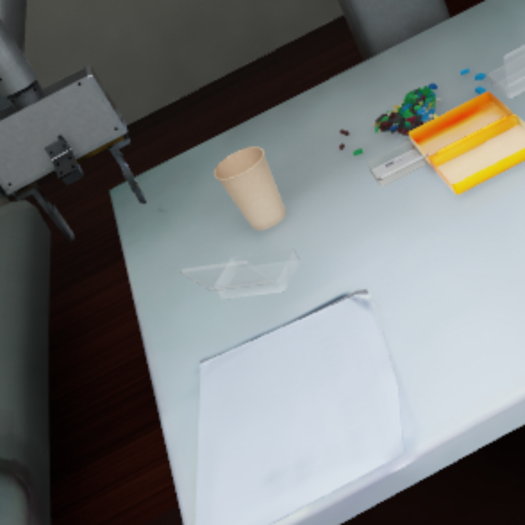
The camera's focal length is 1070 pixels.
Input: The beige paper cup at (258,202) width in m?
Output: 0.06 m
Input: How far are the orange rectangular container at (461,138) and the beige paper cup at (258,202) from each other in m?
Output: 0.28 m
Input: What's the real length of the beige paper cup at (258,202), longest dimension in m?
Output: 0.11 m
